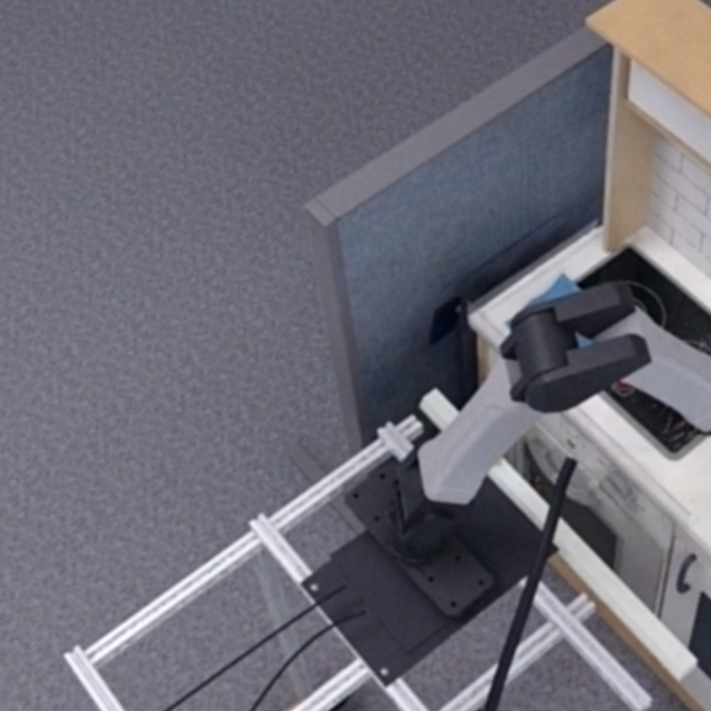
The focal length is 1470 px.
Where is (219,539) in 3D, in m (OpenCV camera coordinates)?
(-0.226, 0.305, 2.485)

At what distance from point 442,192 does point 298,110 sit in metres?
1.247

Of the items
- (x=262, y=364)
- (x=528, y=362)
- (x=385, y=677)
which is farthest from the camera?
(x=262, y=364)

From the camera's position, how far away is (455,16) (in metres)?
3.131

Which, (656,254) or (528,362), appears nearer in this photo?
(528,362)

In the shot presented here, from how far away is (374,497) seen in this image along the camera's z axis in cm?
174.8

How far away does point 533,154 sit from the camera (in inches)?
75.07

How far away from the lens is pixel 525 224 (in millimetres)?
2017

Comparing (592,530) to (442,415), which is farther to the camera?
(592,530)

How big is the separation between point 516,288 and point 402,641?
511 millimetres

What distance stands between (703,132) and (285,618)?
0.843 metres

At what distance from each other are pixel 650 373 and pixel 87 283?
1597mm

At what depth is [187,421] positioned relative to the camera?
2.620 metres

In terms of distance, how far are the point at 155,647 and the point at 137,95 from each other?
1.233 metres

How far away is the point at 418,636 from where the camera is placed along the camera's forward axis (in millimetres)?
1661

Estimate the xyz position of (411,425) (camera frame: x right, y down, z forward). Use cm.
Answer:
(7.1, 8.7, 185.4)

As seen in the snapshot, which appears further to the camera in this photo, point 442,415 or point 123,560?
point 123,560

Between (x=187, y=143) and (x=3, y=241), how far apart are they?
16.40 inches

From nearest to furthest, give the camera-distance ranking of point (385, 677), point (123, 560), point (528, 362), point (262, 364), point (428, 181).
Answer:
point (528, 362), point (385, 677), point (428, 181), point (123, 560), point (262, 364)

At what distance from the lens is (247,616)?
240.3 centimetres

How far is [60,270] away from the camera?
2836mm

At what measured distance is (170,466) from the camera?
2.572 m

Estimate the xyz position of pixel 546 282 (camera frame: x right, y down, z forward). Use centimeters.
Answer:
(25.2, -9.6, 192.9)
